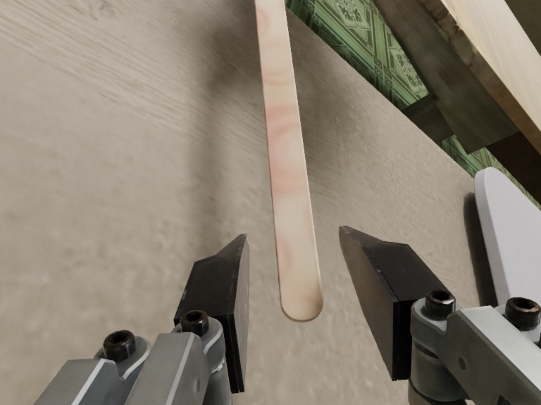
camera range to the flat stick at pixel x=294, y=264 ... 5.1in
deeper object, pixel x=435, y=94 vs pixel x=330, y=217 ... pixel x=435, y=94
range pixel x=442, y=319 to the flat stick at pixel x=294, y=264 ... 2.6in
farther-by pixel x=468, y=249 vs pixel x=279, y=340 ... 7.0in
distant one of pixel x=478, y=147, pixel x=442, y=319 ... pixel x=478, y=147
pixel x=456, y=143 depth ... 51.0in
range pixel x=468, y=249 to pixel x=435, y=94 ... 11.4in
